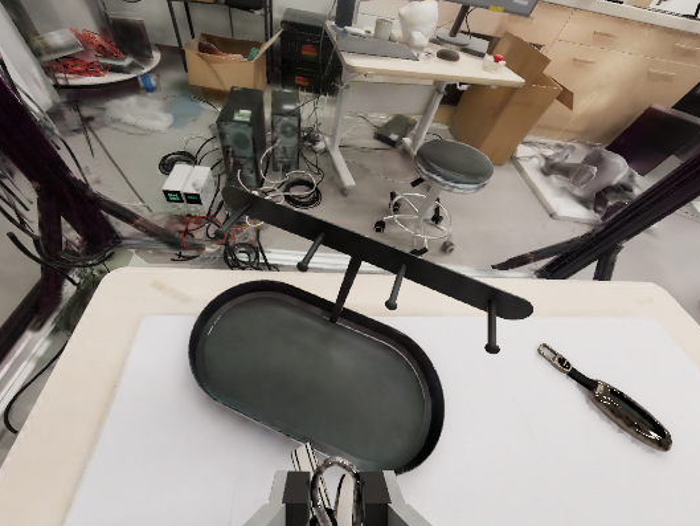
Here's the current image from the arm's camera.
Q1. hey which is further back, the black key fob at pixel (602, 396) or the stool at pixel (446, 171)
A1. The stool

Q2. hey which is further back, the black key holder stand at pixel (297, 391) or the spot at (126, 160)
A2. The spot at (126, 160)

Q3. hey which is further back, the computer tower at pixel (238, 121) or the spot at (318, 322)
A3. The computer tower at pixel (238, 121)

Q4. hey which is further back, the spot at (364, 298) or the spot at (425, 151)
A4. The spot at (425, 151)

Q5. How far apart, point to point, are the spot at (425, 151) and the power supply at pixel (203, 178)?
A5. 0.984 metres

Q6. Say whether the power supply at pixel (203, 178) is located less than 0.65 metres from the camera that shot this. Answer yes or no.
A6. No

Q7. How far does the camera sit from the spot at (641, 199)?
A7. 1.069 metres

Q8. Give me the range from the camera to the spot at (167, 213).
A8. 1.178 metres

